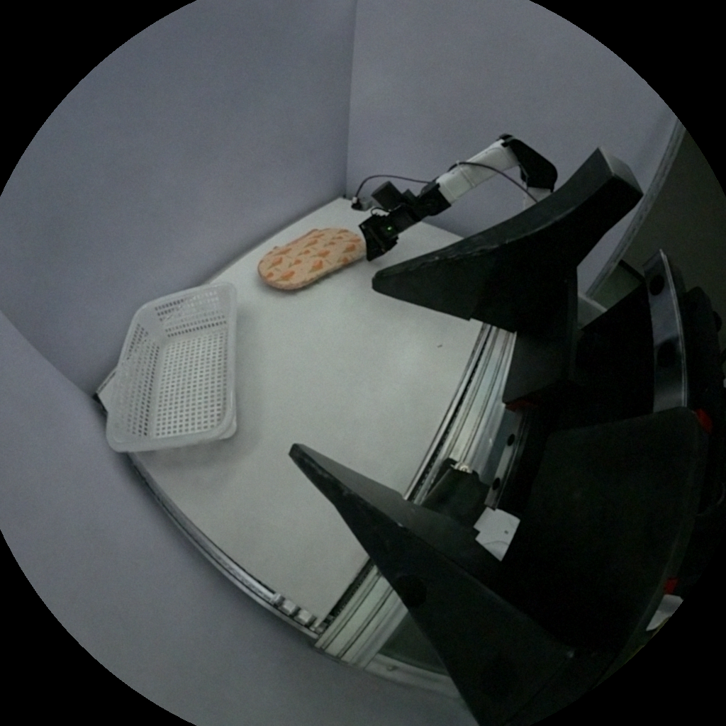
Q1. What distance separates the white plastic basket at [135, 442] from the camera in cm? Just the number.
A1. 31.8

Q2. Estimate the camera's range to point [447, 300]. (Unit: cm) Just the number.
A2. 12.4

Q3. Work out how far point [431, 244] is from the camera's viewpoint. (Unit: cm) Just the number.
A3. 82.9

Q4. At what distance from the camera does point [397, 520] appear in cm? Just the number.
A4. 6.3

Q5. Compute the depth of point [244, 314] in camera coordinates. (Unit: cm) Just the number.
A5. 61.4

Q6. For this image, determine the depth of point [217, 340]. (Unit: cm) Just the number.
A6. 56.4

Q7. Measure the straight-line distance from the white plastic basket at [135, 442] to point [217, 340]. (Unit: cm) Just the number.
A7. 30.4

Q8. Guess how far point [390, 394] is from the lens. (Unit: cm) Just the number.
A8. 51.9

